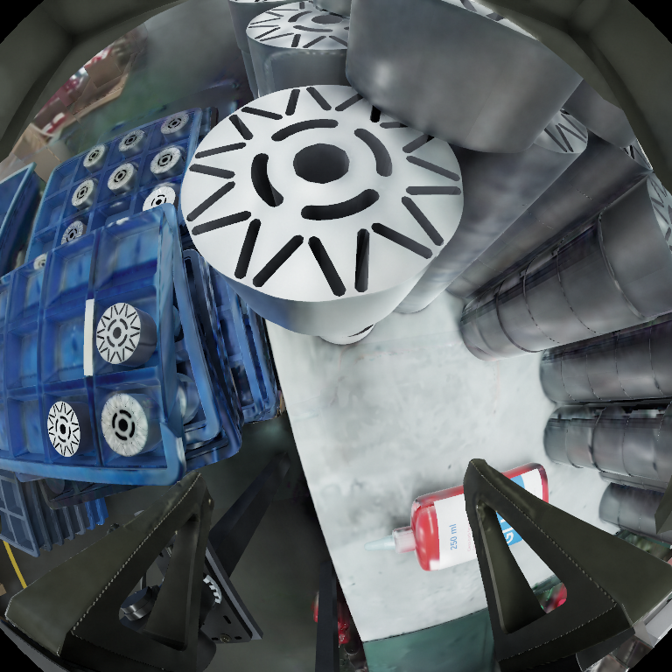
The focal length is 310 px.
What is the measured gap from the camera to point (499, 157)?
90 millimetres

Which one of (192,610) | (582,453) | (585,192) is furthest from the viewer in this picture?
(582,453)

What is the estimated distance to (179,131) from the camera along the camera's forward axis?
20.93 inches

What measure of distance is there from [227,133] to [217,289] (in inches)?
25.84

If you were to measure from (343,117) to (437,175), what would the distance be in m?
0.03

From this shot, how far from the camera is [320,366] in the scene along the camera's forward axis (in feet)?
1.01

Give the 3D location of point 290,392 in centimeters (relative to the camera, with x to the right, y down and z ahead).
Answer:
(-4.6, 5.7, 30.4)

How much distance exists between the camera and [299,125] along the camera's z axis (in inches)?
2.88

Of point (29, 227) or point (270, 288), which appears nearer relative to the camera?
point (270, 288)

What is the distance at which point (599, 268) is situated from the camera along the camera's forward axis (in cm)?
12.1

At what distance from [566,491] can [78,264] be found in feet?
2.58

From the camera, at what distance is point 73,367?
334mm

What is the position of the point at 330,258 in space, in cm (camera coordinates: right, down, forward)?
(-0.1, -1.7, 6.4)

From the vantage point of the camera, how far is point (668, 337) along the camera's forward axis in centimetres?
13.4

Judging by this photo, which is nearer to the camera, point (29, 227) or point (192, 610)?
point (192, 610)

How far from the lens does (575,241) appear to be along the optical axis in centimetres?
14.2

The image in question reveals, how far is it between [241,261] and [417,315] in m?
0.28
